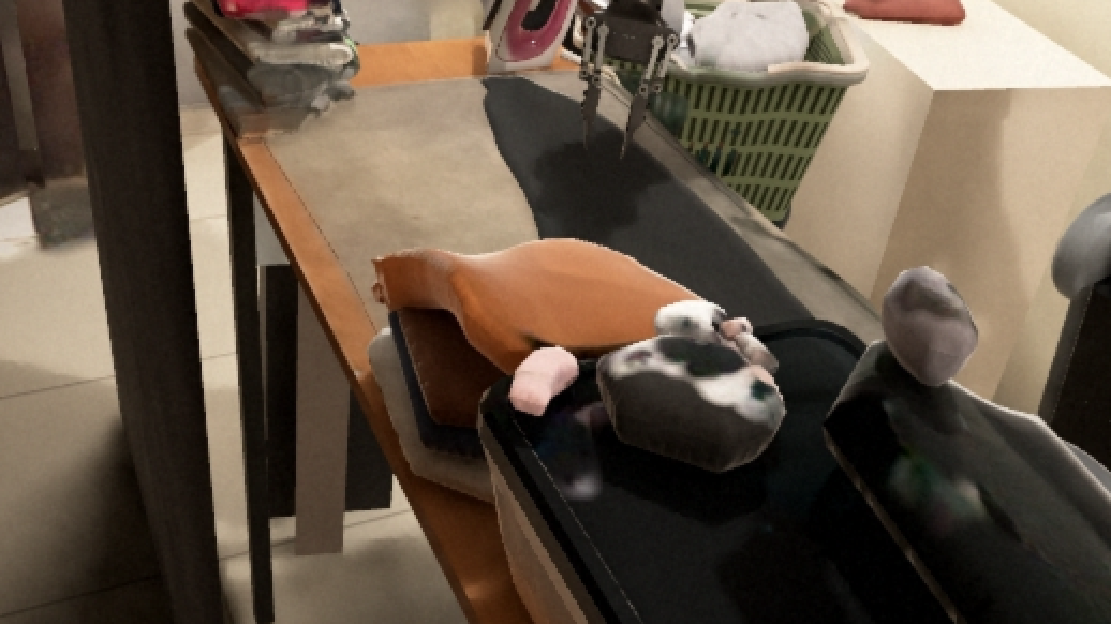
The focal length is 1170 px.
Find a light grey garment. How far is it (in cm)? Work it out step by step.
Pixel: (775, 28)
Edge pixels: (687, 34), (808, 38)
Span in pixels = sqrt((808 - 687)^2 + (38 - 34)^2) = 121 px
True span ≈ 16.1 cm
Distance from the camera = focal length * true span / span in pixels = 1170 * 16.1 / 121 = 155.7 cm
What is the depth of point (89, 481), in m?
2.04
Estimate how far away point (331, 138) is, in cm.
121.7
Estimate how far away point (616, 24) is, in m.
1.08
